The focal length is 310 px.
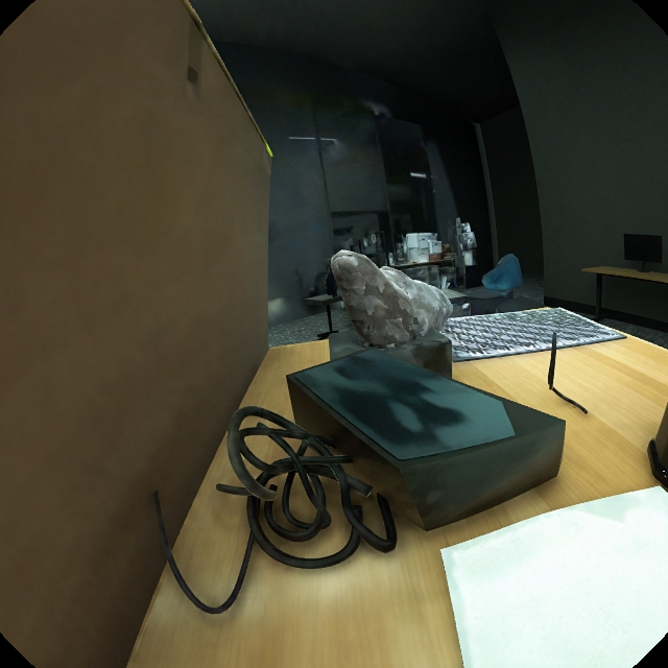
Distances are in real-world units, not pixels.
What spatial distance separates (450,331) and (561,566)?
1.373 ft

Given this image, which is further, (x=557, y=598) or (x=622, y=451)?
(x=622, y=451)

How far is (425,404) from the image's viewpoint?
167 mm

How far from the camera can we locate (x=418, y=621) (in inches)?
3.61

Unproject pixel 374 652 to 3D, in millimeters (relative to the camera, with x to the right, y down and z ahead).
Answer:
(17, 135, 80)

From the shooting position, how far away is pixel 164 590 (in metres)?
0.11

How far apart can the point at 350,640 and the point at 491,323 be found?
1.683 ft

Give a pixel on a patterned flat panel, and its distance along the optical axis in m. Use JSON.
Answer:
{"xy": [497, 330], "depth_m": 0.453}

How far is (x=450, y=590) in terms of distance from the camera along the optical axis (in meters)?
0.10

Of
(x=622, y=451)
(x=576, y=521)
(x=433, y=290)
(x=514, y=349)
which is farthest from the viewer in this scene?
(x=433, y=290)

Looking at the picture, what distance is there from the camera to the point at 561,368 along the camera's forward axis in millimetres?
293

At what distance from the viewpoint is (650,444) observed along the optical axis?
13.0cm

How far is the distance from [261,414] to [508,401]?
0.482 ft

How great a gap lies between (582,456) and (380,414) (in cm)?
16.2

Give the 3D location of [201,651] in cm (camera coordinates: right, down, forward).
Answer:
(-6.1, 14.6, 7.8)

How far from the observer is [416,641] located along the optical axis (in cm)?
8.2

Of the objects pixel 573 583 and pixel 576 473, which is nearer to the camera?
pixel 573 583

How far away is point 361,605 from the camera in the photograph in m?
0.10
